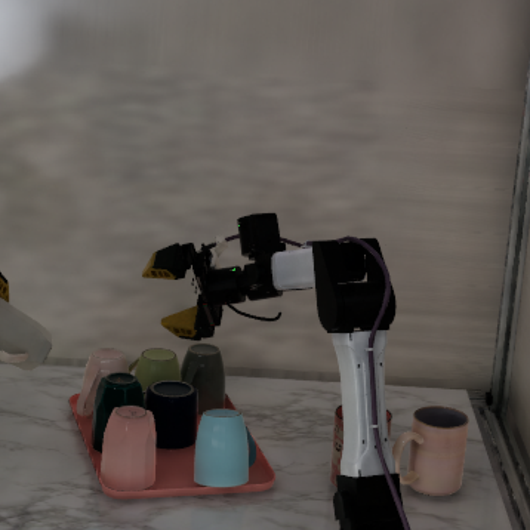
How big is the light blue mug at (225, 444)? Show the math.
Physical span ~ 12.1 cm
Edge pixels: (225, 408), (225, 487)
Apparent span = 487 - 408 = 79 px
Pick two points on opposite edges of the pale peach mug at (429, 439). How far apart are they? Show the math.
Physical span ~ 14.0 cm
Edge pixels: (423, 494), (434, 405)
Apparent span = sqrt((434 - 423)**2 + (494 - 405)**2) = 90 px
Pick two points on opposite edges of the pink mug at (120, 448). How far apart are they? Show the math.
Physical span ~ 7.8 cm
Edge pixels: (102, 448), (155, 448)
Apparent span = 155 - 102 = 53 px
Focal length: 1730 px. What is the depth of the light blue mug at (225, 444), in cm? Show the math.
Distance from the camera = focal length * physical span / apparent span = 1730 * 12.1 / 79 = 265.0 cm
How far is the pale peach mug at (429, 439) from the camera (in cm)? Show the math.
Distance from the camera = focal length * physical span / apparent span = 1730 * 14.0 / 90 = 269.1 cm
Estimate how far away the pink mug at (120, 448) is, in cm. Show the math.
Distance from the camera = focal length * physical span / apparent span = 1730 * 7.8 / 53 = 254.6 cm
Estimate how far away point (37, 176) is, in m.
2.970
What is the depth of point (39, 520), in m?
2.475
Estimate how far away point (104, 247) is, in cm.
301.6
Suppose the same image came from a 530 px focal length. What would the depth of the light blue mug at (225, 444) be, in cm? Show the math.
Distance from the camera = focal length * physical span / apparent span = 530 * 12.1 / 79 = 81.2 cm
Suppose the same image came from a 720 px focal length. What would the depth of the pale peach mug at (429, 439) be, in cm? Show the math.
Distance from the camera = focal length * physical span / apparent span = 720 * 14.0 / 90 = 112.0 cm
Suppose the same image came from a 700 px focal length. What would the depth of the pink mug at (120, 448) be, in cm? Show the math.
Distance from the camera = focal length * physical span / apparent span = 700 * 7.8 / 53 = 103.0 cm
